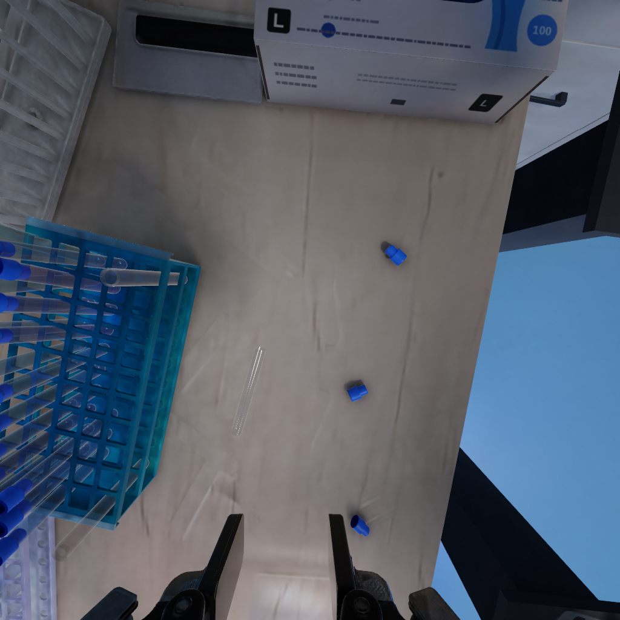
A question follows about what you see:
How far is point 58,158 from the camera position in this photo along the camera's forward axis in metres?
0.253

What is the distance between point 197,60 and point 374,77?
0.167 meters

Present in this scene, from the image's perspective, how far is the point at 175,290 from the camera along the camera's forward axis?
23.9 centimetres

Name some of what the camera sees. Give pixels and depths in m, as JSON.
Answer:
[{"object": "flat grey slab", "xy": [190, 60], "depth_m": 0.246}, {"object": "clear test tube", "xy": [74, 537], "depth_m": 0.196}]

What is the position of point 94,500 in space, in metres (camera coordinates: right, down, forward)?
(-0.188, 0.166, 0.229)

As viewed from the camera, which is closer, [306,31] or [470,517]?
[306,31]

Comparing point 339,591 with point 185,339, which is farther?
point 185,339

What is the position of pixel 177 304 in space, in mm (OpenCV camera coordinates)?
(-121, -5, 241)

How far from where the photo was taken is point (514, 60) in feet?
0.625

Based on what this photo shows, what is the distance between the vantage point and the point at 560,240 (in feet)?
1.502

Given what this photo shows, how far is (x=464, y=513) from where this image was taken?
47.4cm

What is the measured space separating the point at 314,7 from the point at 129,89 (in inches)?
7.33

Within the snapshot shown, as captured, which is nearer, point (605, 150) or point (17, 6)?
point (17, 6)

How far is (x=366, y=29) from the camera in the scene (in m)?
0.188

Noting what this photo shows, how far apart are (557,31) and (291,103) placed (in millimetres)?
205

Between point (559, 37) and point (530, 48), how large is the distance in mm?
22

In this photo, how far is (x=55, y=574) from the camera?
1.003 ft

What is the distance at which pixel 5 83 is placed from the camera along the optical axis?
0.242 metres
